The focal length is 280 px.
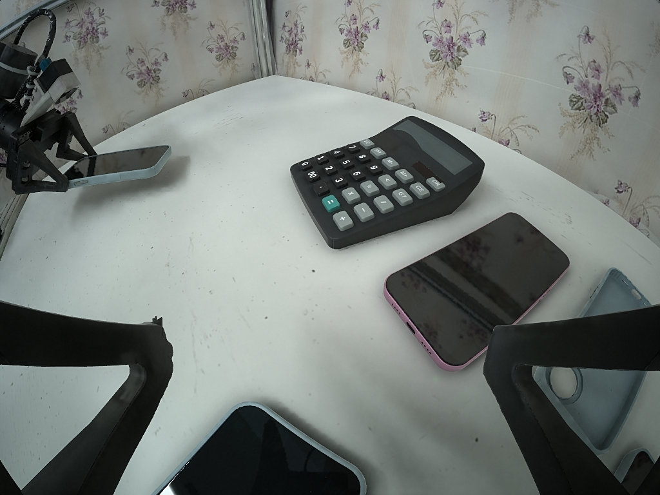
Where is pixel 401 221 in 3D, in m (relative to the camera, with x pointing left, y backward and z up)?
(-0.052, -0.201, 0.019)

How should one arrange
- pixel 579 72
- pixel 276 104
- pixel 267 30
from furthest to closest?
pixel 267 30 > pixel 276 104 > pixel 579 72

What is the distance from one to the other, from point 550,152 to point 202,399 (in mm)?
459

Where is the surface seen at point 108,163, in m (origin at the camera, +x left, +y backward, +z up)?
(0.263, -0.256, 0.100)

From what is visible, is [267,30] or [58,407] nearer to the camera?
[58,407]

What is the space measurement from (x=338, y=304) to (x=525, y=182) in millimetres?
250

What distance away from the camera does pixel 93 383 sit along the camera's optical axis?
12.5 centimetres

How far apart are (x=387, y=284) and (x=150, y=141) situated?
1.532ft

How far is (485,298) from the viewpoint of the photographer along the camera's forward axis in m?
0.15

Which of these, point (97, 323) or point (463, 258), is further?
point (463, 258)

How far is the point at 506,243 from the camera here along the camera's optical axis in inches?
7.18

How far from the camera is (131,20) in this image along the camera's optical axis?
0.39 metres

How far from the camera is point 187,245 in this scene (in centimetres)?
21.0

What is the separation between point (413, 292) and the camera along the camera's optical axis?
160 mm

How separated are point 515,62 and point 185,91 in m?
0.73

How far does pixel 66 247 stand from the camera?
0.730 ft

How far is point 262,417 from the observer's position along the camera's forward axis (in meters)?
0.11
